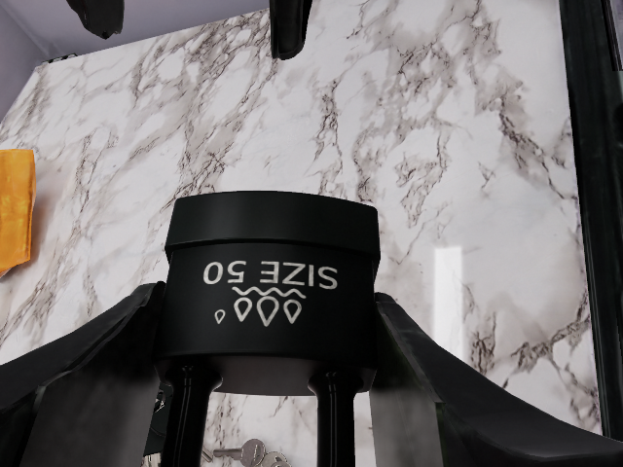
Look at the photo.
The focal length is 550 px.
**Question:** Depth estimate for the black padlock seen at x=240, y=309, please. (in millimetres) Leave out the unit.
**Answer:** 129

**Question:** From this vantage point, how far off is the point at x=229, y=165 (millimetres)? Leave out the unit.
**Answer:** 532

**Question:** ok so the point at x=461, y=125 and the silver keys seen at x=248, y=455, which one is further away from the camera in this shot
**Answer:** point at x=461, y=125

